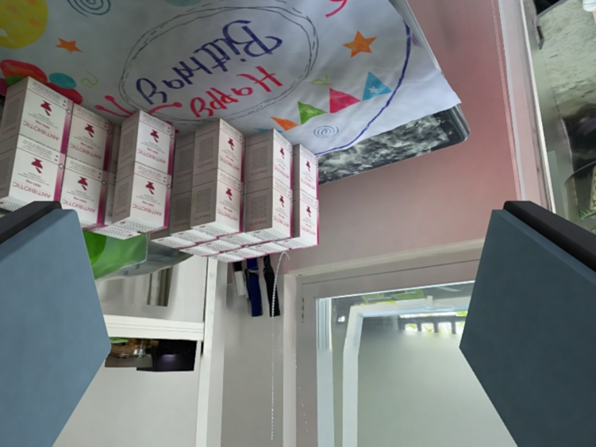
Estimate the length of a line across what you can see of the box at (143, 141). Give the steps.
Actual span ≈ 8.7 cm
Edges: (120, 139), (173, 144)
Span in pixels = √((173 − 120)² + (144 − 139)²) = 53 px
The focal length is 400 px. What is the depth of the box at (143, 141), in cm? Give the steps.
Distance = focal length × actual span ÷ span in pixels = 400 × 8.7 ÷ 53 = 65.7 cm
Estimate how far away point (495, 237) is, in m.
0.06
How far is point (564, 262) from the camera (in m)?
0.05
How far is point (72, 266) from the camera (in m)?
0.06
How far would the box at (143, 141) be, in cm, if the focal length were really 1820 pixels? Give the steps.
Distance = focal length × actual span ÷ span in pixels = 1820 × 8.7 ÷ 53 = 298.8 cm
